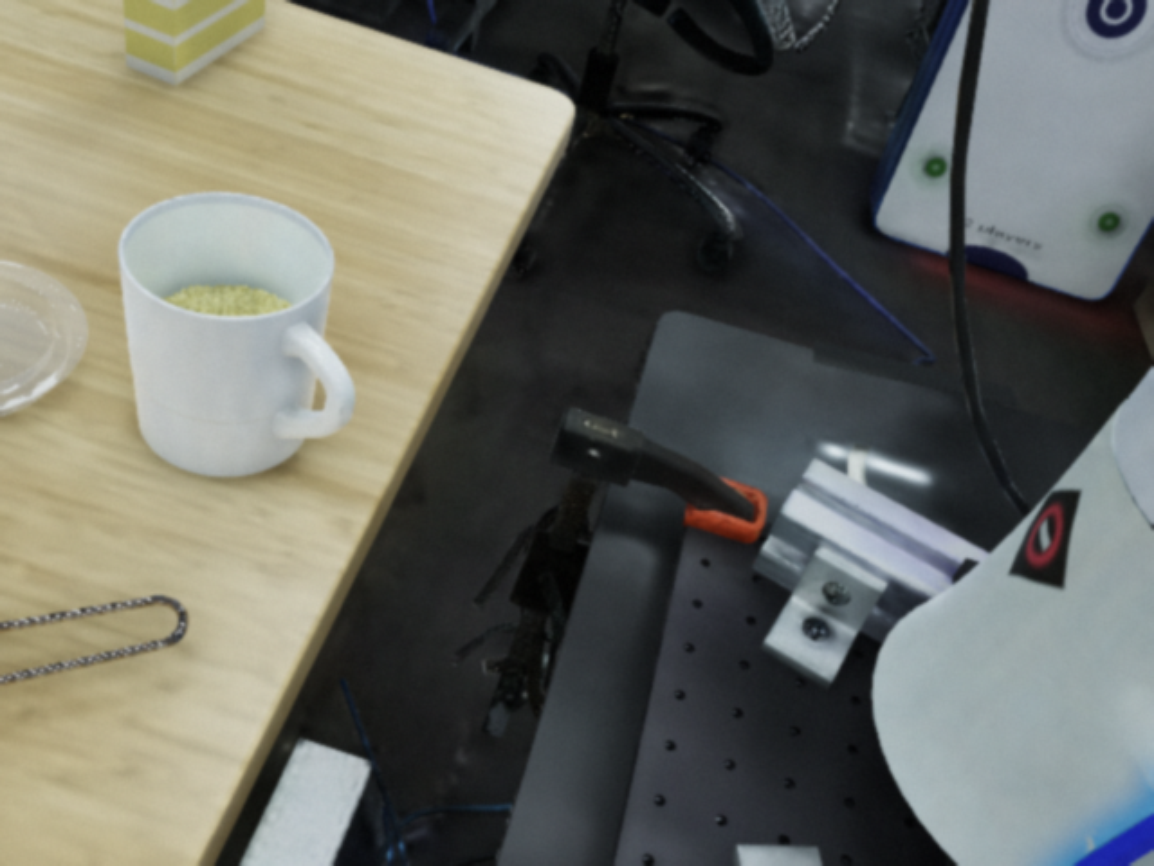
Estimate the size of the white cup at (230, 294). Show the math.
Physical size ≈ 10.5 cm
Opposite edges: (216, 193), (256, 472)
Size in pixels = √((256 − 216)² + (472 − 193)²) = 282 px
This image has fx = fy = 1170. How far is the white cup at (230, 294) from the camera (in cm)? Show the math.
Depth = focal length × physical size / size in pixels = 1170 × 10.5 / 282 = 43.6 cm
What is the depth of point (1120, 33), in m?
1.901
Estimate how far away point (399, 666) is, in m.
1.274
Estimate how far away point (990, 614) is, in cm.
38.7
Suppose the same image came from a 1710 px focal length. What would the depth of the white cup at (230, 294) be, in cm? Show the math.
Depth = focal length × physical size / size in pixels = 1710 × 10.5 / 282 = 63.7 cm
